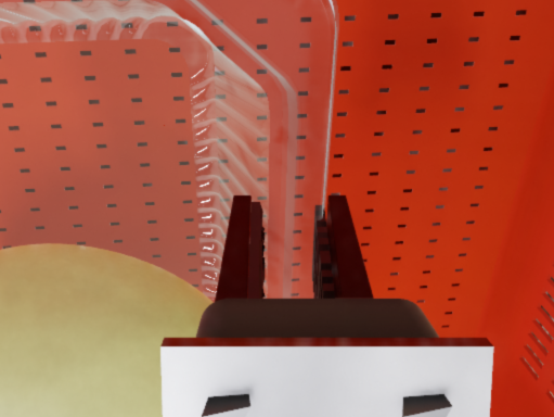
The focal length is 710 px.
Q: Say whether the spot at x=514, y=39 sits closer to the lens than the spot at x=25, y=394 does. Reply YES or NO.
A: NO
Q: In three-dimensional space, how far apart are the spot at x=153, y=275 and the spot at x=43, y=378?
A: Straight line: 39 mm.
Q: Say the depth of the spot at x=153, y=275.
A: Somewhere near 178 mm.
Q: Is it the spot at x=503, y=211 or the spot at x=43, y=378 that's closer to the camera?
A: The spot at x=43, y=378 is closer.
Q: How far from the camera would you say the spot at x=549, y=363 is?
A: About 256 mm.
